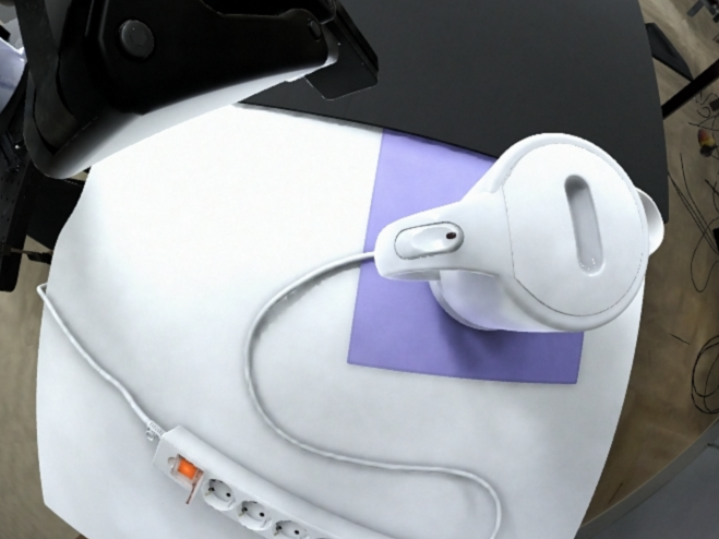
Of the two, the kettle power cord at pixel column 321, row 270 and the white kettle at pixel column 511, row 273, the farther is the kettle power cord.
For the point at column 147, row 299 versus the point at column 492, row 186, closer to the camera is the point at column 492, row 186.
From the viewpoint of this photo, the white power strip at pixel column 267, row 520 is 30.8 centimetres away.
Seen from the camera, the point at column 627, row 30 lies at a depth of 36.5 centimetres.
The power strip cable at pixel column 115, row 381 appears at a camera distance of 35.0 centimetres.
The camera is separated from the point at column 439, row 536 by 31.8 centimetres.
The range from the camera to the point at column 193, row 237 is 37.1 centimetres.
